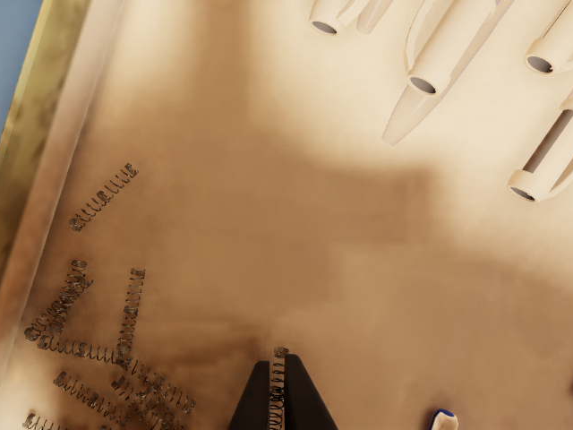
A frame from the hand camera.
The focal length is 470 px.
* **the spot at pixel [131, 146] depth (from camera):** 0.129 meters.
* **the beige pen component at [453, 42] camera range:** 0.112 meters.
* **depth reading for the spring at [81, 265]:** 0.124 meters.
